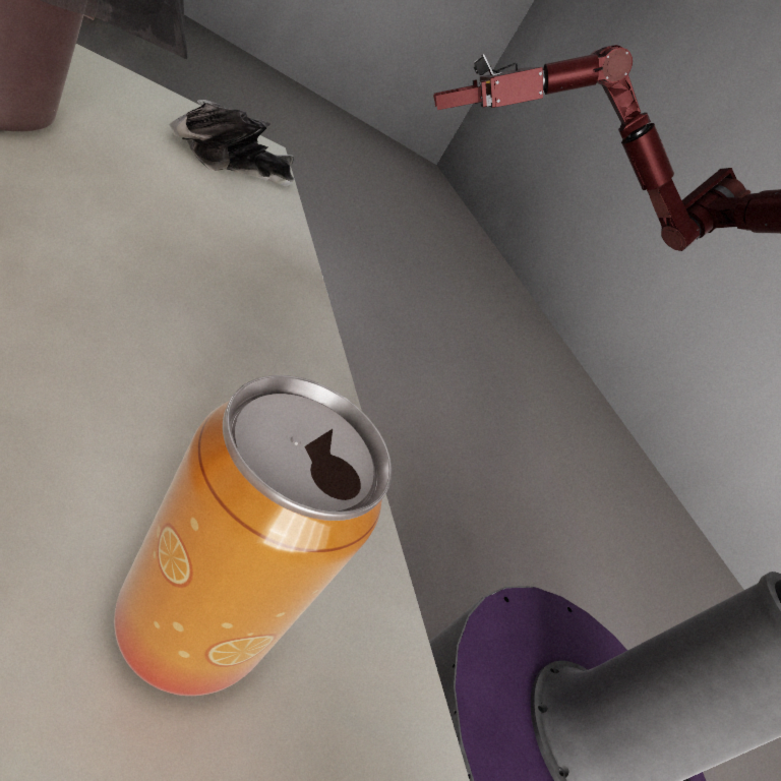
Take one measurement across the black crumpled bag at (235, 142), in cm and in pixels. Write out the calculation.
Physical size: about 16.3 cm
Edges: (169, 123), (293, 160)
Apparent size = sqrt((293 - 169)^2 + (160 - 123)^2) = 129 px
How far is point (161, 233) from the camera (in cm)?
42.0
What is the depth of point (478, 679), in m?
0.83
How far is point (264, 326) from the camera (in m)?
0.40
